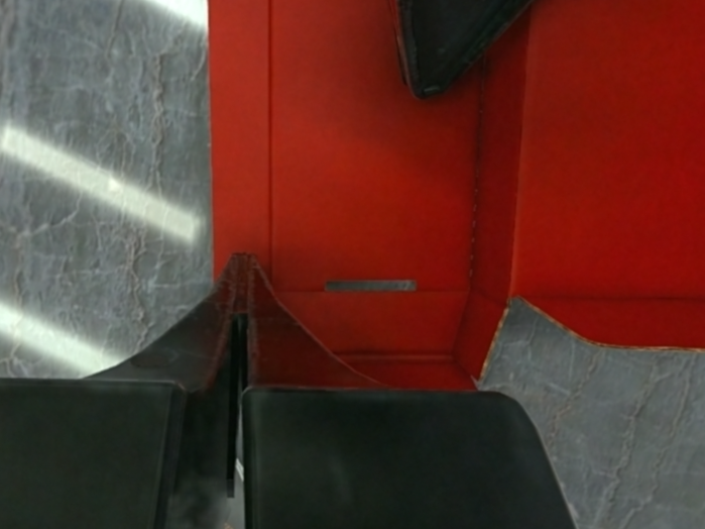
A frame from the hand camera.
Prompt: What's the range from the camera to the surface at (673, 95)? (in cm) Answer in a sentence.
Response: The estimated depth of the surface at (673, 95) from the camera is 14 cm.

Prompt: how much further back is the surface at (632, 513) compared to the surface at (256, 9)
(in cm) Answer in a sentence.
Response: Measured from the camera, the surface at (632, 513) sits behind the surface at (256, 9) by 9 cm.

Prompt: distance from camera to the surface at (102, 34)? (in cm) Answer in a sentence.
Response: The distance from the camera to the surface at (102, 34) is 12 cm.

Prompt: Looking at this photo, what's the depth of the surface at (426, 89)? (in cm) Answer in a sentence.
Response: Measured from the camera, the surface at (426, 89) is 14 cm away.

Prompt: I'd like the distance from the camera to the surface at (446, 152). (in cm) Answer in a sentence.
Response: The distance between the camera and the surface at (446, 152) comes out to 16 cm.

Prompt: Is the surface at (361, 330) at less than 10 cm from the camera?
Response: No.

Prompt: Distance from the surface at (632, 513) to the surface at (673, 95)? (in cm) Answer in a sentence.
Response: The Euclidean distance from the surface at (673, 95) to the surface at (632, 513) measures 17 cm.

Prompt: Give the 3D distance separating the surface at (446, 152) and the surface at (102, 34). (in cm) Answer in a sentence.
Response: Between the surface at (446, 152) and the surface at (102, 34), the distance is 13 cm.

